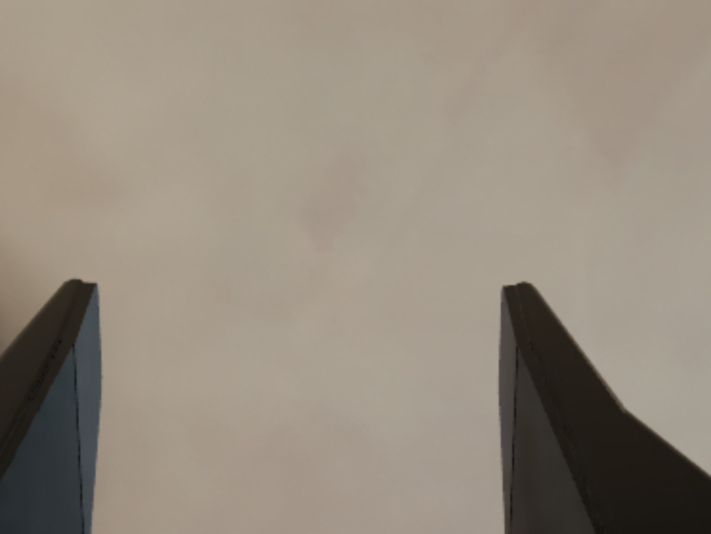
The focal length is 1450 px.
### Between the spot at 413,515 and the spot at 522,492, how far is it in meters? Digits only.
0.207

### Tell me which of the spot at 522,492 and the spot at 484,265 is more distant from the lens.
spot at 484,265

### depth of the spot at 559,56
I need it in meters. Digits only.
0.274

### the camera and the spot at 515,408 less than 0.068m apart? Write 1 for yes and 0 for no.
0

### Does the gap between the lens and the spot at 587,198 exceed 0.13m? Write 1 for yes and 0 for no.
1

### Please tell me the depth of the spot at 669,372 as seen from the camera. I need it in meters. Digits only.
0.310

